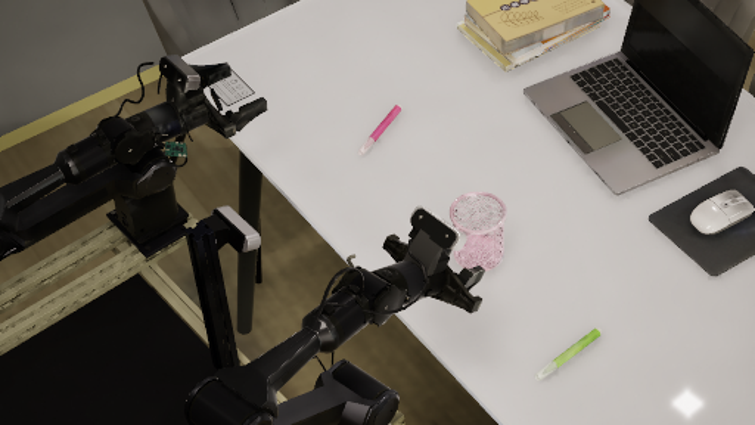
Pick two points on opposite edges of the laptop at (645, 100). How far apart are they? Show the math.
Real span ≈ 31.9 cm
Endpoints: (579, 154), (734, 31)
Apparent span = √((734 - 579)² + (154 - 31)²) = 198 px
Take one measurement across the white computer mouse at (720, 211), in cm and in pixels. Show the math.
Real span ≈ 5.4 cm
Endpoints: (713, 197), (729, 227)
Apparent span = √((729 - 713)² + (227 - 197)²) = 34 px
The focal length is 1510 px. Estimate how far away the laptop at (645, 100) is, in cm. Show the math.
Depth = focal length · real span / apparent span = 1510 · 31.9 / 198 = 243.3 cm
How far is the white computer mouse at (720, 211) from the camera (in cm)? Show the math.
Depth = focal length · real span / apparent span = 1510 · 5.4 / 34 = 239.8 cm
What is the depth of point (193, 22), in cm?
316.5
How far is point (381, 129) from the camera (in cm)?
256.7
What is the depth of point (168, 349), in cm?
232.7
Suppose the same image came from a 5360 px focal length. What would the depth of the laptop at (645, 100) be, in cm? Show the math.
Depth = focal length · real span / apparent span = 5360 · 31.9 / 198 = 863.6 cm
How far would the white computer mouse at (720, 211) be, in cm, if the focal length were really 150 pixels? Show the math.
Depth = focal length · real span / apparent span = 150 · 5.4 / 34 = 23.8 cm
